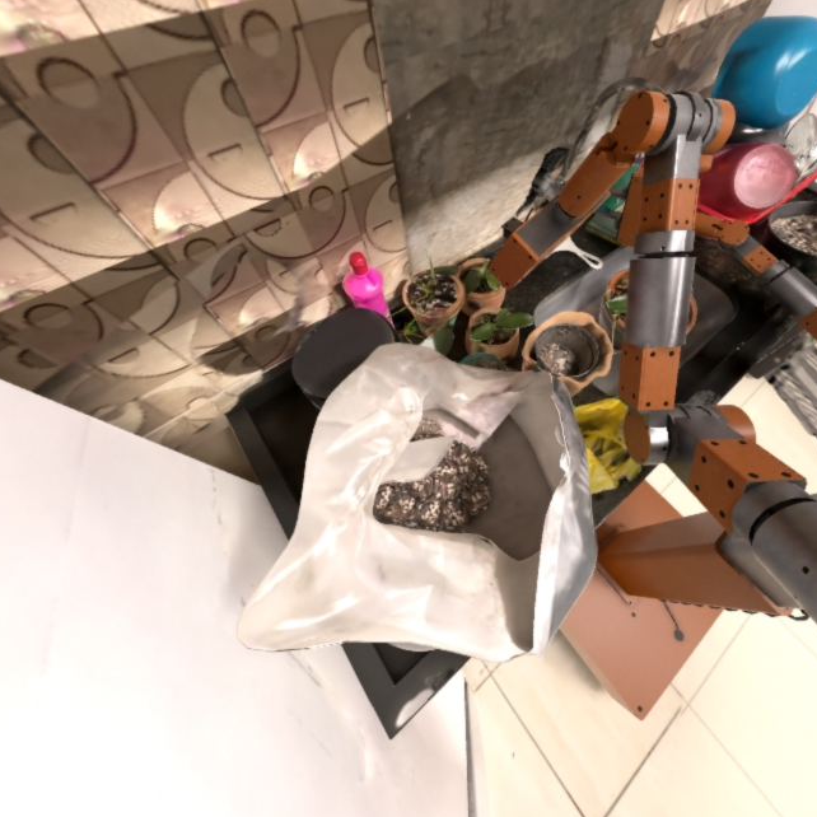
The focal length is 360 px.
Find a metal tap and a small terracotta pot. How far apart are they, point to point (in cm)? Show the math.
Metal tap: pixel (547, 190), depth ≈ 85.3 cm
Small terracotta pot: pixel (488, 335), depth ≈ 66.2 cm
Difference across the image ≈ 39.3 cm
Depth difference = 85.3 - 66.2 = 19.1 cm
Total distance = √(difference across the image² + depth difference²) = √(39.3² + 19.1²) = 43.7 cm
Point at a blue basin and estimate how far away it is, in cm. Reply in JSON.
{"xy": [778, 48], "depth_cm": 73.5}
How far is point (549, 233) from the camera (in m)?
0.428
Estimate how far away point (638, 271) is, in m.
0.351
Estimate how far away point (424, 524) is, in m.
0.499
